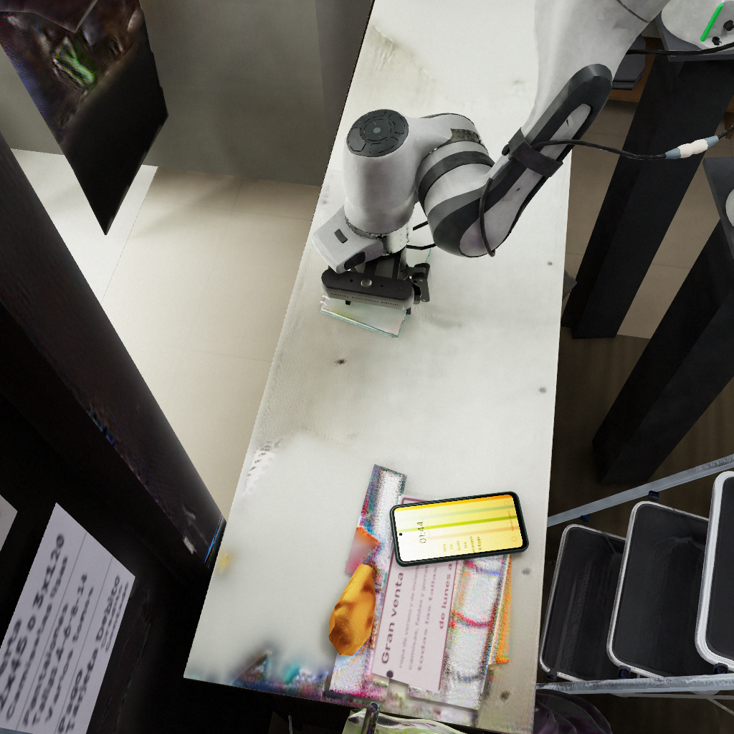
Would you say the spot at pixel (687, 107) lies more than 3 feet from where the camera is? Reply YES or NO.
YES

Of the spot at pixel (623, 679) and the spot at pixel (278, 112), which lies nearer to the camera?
spot at pixel (623, 679)

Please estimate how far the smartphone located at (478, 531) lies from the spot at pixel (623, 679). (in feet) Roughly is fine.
2

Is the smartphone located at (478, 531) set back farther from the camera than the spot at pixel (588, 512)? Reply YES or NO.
NO

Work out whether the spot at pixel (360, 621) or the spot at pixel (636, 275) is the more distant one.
spot at pixel (636, 275)

